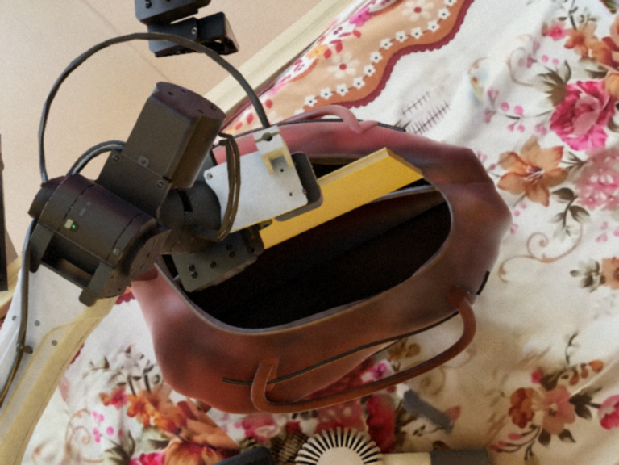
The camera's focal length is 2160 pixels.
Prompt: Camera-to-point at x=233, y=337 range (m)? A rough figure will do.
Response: 1.8

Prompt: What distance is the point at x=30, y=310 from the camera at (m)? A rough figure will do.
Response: 1.5

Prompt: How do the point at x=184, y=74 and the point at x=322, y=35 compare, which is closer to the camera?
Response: point at x=322, y=35

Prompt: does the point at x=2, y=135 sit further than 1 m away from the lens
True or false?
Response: true

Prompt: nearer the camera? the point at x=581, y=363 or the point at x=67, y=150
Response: point at x=581, y=363

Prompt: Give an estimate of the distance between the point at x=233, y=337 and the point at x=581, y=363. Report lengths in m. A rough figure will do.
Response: 0.4

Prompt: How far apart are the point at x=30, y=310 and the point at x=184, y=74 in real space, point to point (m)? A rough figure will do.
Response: 1.1

